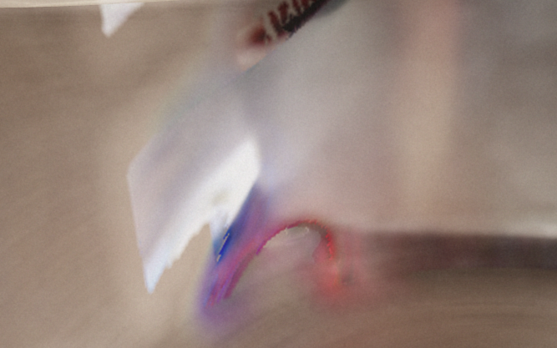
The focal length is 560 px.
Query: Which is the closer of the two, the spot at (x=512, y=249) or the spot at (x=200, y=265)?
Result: The spot at (x=200, y=265).
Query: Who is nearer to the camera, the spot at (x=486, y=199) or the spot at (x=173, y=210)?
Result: The spot at (x=173, y=210).
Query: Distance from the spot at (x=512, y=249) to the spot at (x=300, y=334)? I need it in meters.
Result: 0.132m.
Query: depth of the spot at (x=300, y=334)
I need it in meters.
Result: 0.288m.
